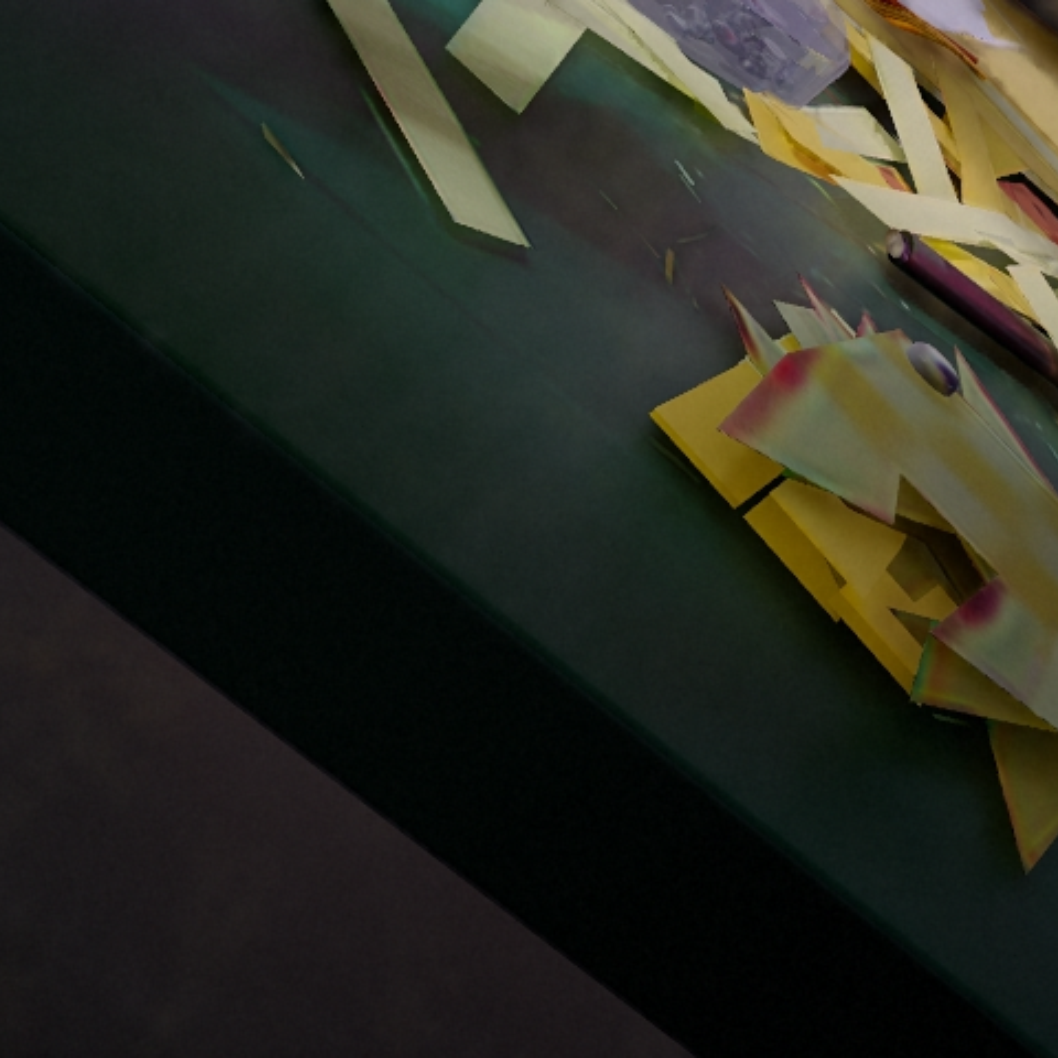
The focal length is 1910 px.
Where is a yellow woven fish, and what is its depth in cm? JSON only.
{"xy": [843, 437], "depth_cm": 29.2}
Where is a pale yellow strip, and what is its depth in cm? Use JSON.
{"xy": [457, 157], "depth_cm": 28.7}
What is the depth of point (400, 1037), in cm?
128.9
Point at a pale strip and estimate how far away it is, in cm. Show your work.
Position in the image: (532, 40)
Opposite edges: (474, 10), (552, 71)
Size in the image = sqrt((552 - 474)^2 + (71 - 10)^2) = 99 px
True size: about 1.8 cm
Distance = focal length * true size / size in the image = 1910 * 1.8 / 99 = 34.7 cm
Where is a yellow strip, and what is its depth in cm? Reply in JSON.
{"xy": [768, 135], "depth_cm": 41.8}
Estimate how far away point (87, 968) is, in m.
1.15
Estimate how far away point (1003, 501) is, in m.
0.32
